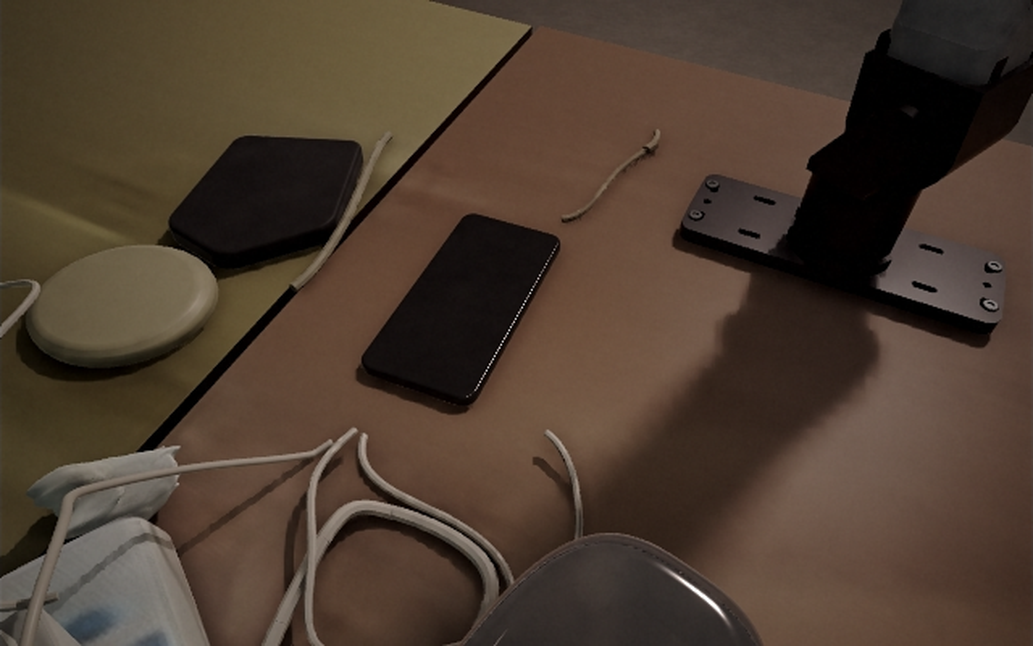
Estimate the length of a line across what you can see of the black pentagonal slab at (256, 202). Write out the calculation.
Actual size ≈ 11.3 cm
Edges: (180, 202), (348, 202)
Size in pixels = 348 - 180 = 168 px
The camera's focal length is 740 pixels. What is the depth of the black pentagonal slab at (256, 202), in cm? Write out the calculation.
Distance = focal length · actual size / size in pixels = 740 · 11.3 / 168 = 49.8 cm
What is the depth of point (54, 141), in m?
0.582
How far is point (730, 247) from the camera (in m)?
0.489
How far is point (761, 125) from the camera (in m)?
0.605
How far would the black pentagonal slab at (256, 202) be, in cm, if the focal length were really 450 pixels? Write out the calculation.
Distance = focal length · actual size / size in pixels = 450 · 11.3 / 168 = 30.3 cm
